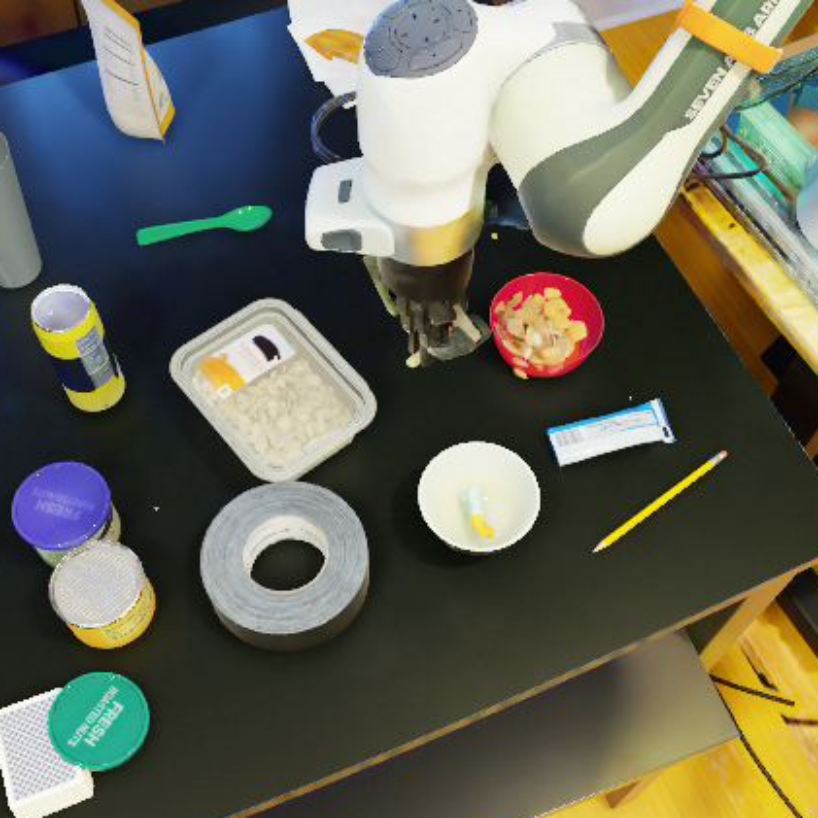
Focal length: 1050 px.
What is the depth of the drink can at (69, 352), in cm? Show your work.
Actual size ≈ 5.9 cm
Edge pixels: (50, 362), (106, 334)
Size in the image = sqrt((106 - 50)^2 + (362 - 334)^2) = 63 px
Distance = focal length * actual size / size in the image = 1050 * 5.9 / 63 = 98.3 cm
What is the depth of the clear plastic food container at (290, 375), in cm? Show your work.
Actual size ≈ 14.7 cm
Edge pixels: (219, 433), (327, 341)
Size in the image = sqrt((327 - 219)^2 + (433 - 341)^2) = 142 px
Distance = focal length * actual size / size in the image = 1050 * 14.7 / 142 = 108.7 cm
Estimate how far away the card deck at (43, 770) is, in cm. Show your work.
Actual size ≈ 10.2 cm
Edge pixels: (20, 701), (57, 809)
Size in the image = sqrt((57 - 20)^2 + (809 - 701)^2) = 114 px
Distance = focal length * actual size / size in the image = 1050 * 10.2 / 114 = 93.9 cm
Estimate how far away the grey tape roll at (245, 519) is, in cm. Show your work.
Actual size ≈ 16.1 cm
Edge pixels: (284, 481), (284, 650)
Size in the image = 650 - 481 = 169 px
Distance = focal length * actual size / size in the image = 1050 * 16.1 / 169 = 100.0 cm
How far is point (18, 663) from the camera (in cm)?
97.1
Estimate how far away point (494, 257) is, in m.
1.208
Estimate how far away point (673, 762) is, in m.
1.223
